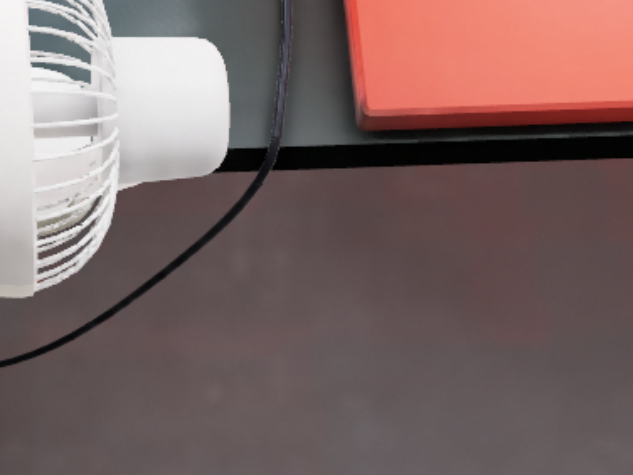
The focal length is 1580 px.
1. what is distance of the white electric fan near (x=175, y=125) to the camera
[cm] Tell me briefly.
Roughly 76.1 centimeters from the viewpoint.
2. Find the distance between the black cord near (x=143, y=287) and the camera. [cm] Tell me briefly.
Somewhere near 111.7 centimeters.
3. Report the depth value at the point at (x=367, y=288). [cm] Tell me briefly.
I'd estimate 171.4 centimeters.
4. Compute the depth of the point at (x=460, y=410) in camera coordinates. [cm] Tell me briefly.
Approximately 167.6 centimeters.
